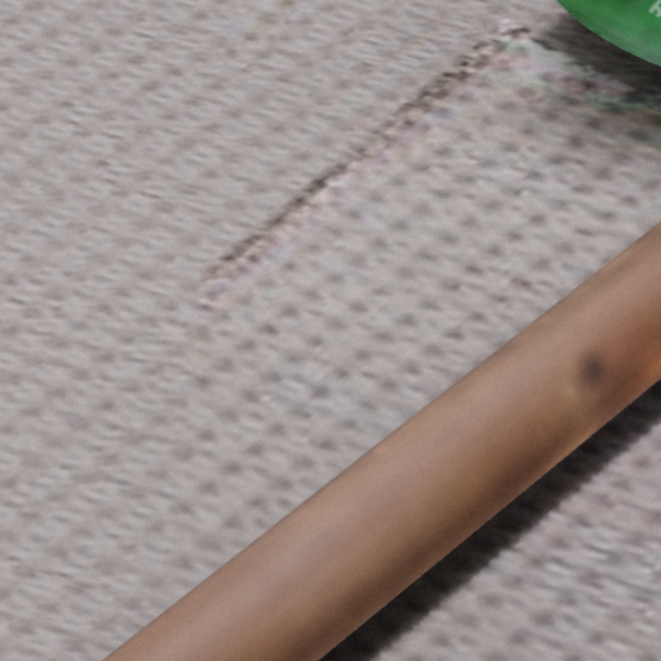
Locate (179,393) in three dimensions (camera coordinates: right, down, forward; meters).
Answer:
(-0.030, 0.013, 0.951)

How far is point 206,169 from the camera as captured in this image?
102.2cm

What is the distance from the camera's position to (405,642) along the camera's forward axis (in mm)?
878

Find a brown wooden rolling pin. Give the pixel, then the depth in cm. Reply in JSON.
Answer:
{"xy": [337, 569], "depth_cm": 86.1}

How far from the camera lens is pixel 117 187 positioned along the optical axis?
1.018 meters

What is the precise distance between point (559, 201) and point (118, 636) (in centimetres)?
17.0

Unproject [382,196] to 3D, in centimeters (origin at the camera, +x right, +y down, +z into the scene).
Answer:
(1.1, -2.8, 100.9)

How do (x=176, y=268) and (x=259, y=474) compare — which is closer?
(x=259, y=474)

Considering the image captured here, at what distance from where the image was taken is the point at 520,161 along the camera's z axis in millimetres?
1018

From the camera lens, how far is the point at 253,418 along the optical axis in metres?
0.942

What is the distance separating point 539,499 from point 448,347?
0.056m

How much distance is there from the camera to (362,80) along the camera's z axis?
105.0 centimetres

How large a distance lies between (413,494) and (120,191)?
16.4 cm

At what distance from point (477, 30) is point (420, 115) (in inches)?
1.50

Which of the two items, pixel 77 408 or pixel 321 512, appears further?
pixel 77 408

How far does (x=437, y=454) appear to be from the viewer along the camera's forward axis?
34.81 inches

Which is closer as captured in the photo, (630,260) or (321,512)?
(321,512)

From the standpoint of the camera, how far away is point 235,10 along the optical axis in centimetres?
108.0
